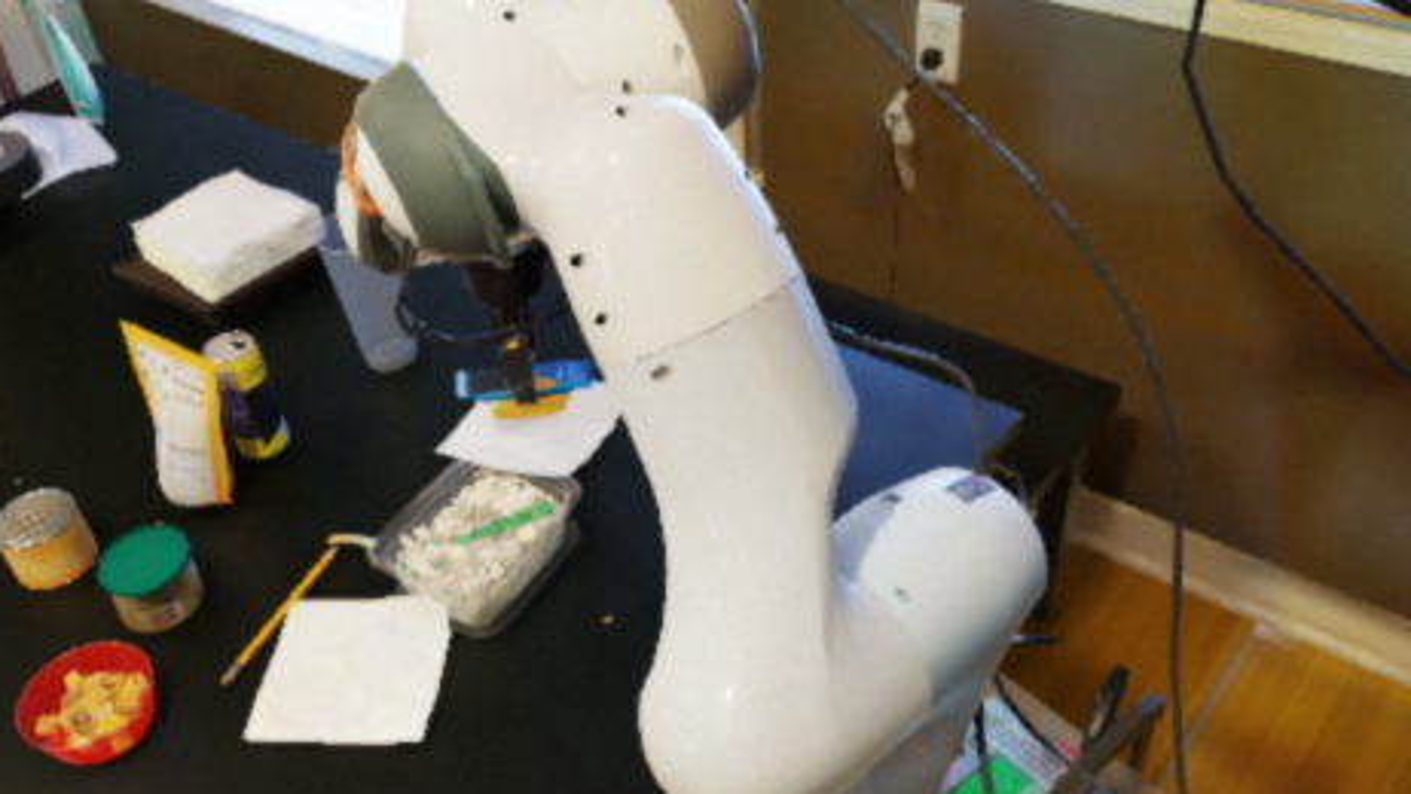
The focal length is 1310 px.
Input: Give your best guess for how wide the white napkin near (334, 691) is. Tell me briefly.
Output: Roughly 16.6 cm.
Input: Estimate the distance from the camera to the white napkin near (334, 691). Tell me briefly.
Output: 119.0 cm.
